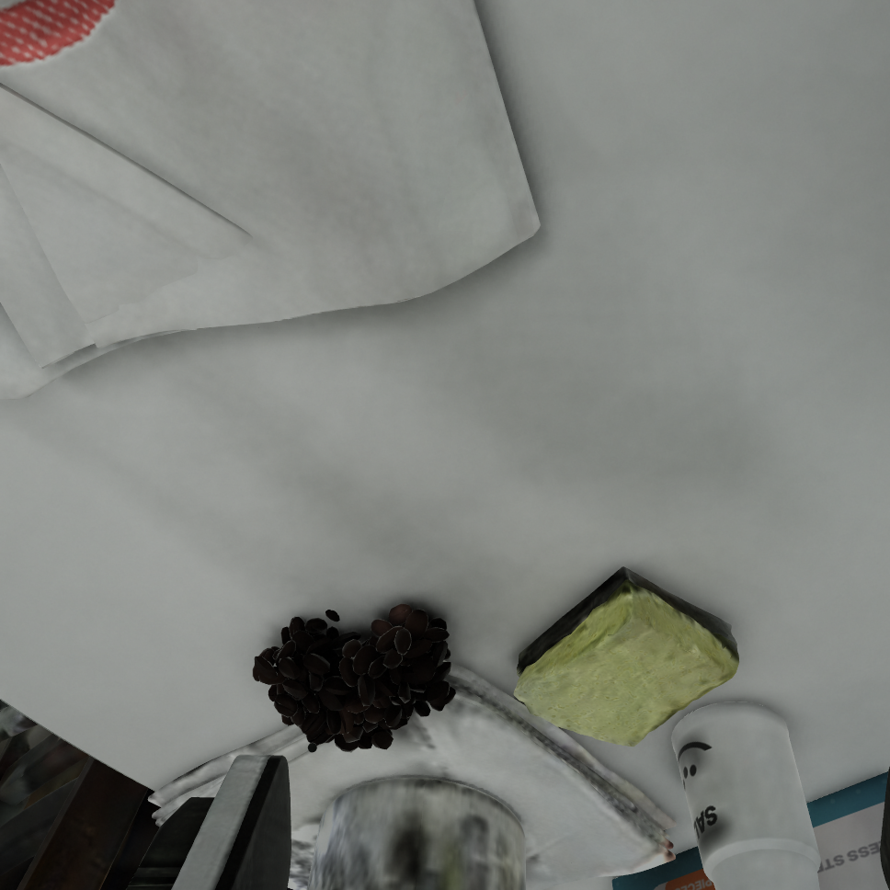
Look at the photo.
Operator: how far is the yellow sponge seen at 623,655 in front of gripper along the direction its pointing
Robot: 113 millimeters
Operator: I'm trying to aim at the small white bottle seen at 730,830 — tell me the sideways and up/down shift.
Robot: Right 72 millimeters, down 114 millimeters
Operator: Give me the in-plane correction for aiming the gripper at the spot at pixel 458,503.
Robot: Left 20 millimeters, up 1 millimeter
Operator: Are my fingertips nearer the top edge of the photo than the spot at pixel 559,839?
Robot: Yes
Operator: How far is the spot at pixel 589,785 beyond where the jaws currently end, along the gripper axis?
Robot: 161 millimeters
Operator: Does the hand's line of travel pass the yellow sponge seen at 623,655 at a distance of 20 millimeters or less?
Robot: No
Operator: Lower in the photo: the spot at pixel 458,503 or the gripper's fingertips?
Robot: The gripper's fingertips
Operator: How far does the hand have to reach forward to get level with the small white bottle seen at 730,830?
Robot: 115 millimeters
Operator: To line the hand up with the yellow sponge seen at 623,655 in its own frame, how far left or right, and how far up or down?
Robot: Right 32 millimeters, down 47 millimeters
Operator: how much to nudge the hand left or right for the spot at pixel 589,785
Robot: Right 32 millimeters
